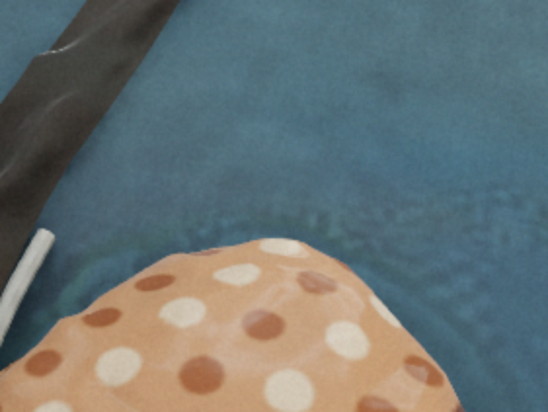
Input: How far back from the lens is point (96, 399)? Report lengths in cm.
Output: 11.3 cm.
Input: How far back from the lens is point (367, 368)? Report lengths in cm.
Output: 11.9 cm.
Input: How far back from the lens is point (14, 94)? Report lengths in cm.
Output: 19.4 cm.
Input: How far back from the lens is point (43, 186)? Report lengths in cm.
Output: 18.2 cm.
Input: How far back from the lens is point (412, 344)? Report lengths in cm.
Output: 13.0 cm.
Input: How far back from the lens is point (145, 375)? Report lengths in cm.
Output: 11.5 cm.
